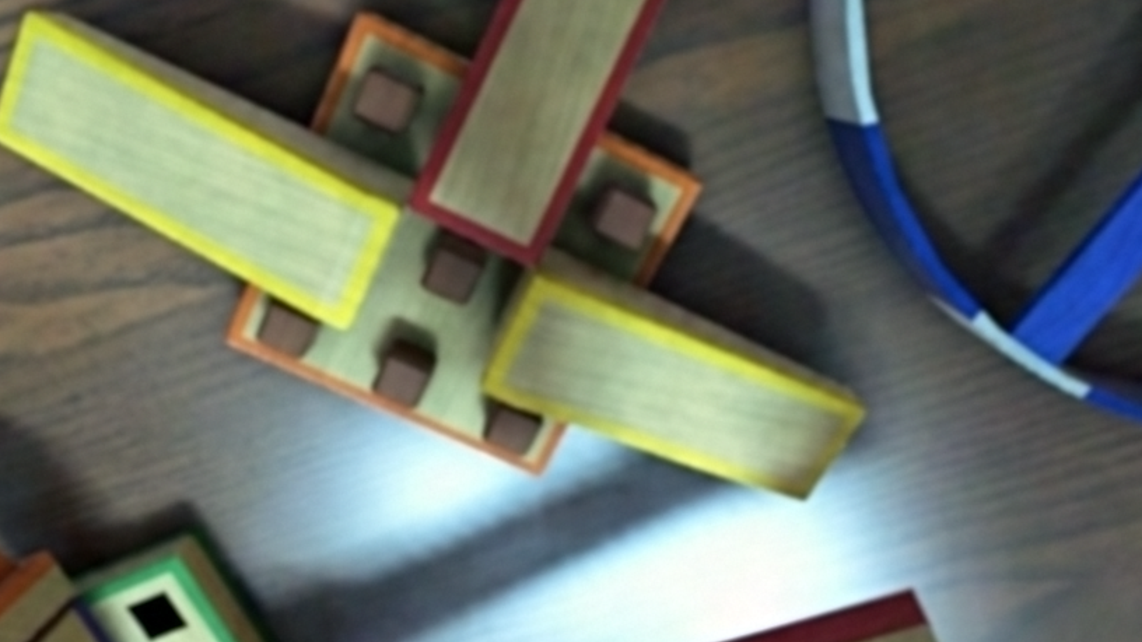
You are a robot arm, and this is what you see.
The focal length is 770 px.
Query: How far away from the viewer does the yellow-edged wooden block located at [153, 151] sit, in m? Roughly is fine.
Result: Maybe 0.17 m.
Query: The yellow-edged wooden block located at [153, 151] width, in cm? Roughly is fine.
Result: 4 cm
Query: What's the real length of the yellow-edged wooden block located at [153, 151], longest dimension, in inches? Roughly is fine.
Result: Maybe 4 in.
